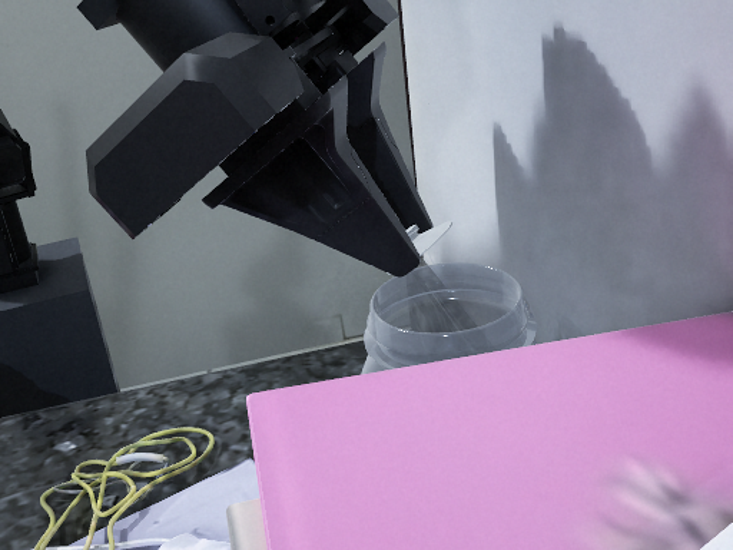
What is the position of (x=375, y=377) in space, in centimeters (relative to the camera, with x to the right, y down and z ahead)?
(0.2, 2.6, 21.0)

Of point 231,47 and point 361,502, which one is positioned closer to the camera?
point 361,502

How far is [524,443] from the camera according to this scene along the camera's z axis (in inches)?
7.09

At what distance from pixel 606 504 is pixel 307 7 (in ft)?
0.662

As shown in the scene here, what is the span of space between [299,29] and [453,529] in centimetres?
21.7

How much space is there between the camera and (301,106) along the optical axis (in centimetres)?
26.1

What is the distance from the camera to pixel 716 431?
0.585ft

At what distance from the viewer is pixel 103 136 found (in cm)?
23.4

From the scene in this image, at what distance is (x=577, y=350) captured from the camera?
21.4 cm

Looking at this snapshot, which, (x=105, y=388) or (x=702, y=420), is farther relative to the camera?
(x=105, y=388)

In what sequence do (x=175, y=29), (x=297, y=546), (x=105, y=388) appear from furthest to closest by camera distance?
(x=105, y=388), (x=175, y=29), (x=297, y=546)

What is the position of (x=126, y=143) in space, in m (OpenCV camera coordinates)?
(-0.065, -0.036, 0.228)

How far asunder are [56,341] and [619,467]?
64.6 cm

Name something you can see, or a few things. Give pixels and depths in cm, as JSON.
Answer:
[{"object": "white disc", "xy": [425, 239], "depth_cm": 31.6}]

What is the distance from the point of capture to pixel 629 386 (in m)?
0.197

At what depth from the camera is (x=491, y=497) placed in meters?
0.165

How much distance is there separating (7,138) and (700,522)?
64.0 cm

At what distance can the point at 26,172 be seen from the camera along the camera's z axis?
0.716 metres
